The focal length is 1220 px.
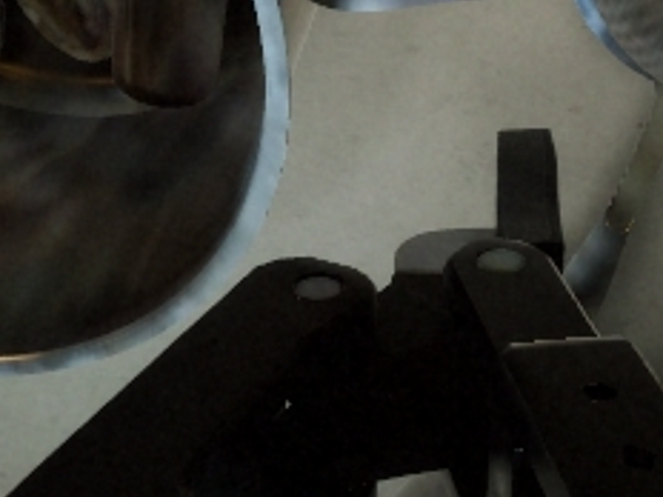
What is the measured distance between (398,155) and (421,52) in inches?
1.38

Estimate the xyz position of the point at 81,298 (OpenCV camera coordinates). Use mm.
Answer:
(-54, 11, 269)

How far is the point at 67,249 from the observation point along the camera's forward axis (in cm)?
28.7

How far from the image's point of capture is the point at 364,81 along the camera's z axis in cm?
32.9

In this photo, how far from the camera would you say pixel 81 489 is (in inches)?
3.69

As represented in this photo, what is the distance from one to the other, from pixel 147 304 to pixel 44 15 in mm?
97

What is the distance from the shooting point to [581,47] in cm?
30.8

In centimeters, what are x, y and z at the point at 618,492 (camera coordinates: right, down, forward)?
(2.0, 1.7, 8.5)

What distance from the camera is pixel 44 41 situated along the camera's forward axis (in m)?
0.333

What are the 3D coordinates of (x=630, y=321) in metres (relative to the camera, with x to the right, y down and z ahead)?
(0.091, 0.022, 0.367)

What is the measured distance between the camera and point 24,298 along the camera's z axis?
0.277 metres

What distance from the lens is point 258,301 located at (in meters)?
0.118

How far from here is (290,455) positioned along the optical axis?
0.411ft

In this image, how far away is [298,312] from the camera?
11.6 centimetres
